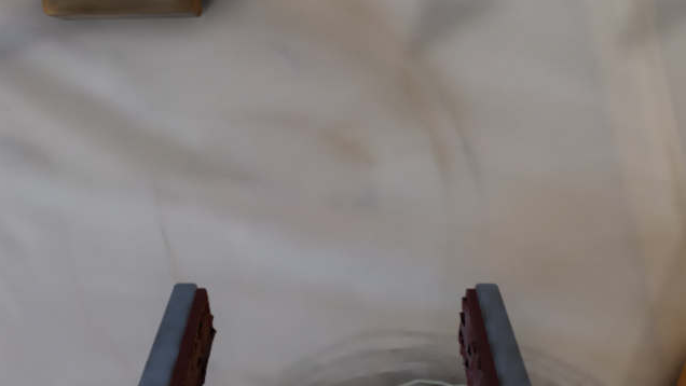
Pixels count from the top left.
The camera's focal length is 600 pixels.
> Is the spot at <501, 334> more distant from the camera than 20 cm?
nope
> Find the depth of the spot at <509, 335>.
13.0 cm
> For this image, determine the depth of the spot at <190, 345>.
12.9 cm
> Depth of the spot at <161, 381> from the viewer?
12.0 cm
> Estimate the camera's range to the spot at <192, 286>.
14.2 cm
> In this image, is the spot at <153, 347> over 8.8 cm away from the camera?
yep
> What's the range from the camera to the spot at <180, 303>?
13.7 cm
